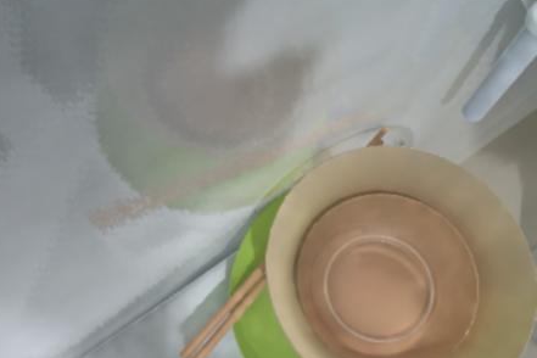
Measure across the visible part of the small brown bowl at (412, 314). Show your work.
Physical size: about 12.5 cm
Edge pixels: (295, 283), (478, 283)
Size in the image = 478 - 295 = 183 px
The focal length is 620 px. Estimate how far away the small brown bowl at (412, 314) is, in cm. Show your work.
Distance from the camera = focal length * physical size / size in the image = 620 * 12.5 / 183 = 42.3 cm
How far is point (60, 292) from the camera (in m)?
0.351
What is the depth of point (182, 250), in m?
0.441
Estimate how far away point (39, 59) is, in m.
0.169
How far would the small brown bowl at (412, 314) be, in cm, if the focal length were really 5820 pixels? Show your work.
Distance from the camera = focal length * physical size / size in the image = 5820 * 12.5 / 183 = 397.5 cm
